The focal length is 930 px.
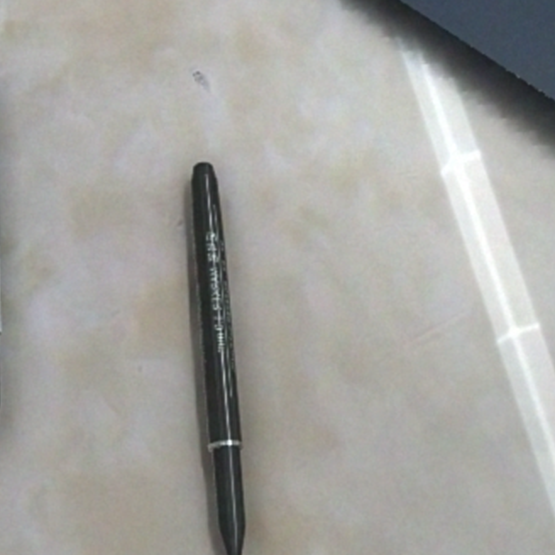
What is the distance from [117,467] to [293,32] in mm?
171

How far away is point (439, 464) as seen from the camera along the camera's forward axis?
0.947 feet

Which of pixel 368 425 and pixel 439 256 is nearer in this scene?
pixel 368 425

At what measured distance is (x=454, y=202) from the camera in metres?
0.325

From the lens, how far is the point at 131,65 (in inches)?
13.36

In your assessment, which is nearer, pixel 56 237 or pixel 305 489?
pixel 305 489

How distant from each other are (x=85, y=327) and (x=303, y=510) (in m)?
0.092

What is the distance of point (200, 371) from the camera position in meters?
0.295

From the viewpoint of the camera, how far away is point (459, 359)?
0.994ft

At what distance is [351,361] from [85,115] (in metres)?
0.128

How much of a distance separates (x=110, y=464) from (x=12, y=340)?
0.053 m

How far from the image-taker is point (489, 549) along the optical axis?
0.916 feet

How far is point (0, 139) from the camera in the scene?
1.063 ft

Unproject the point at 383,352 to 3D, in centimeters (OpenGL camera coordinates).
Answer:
(3.4, -2.5, -30.2)

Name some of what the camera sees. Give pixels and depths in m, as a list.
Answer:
- black pen [224,467]: 0.274 m

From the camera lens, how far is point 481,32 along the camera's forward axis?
335 millimetres

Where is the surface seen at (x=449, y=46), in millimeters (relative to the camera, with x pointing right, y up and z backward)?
(61, 82, -350)

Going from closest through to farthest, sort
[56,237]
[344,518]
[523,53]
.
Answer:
[344,518]
[56,237]
[523,53]
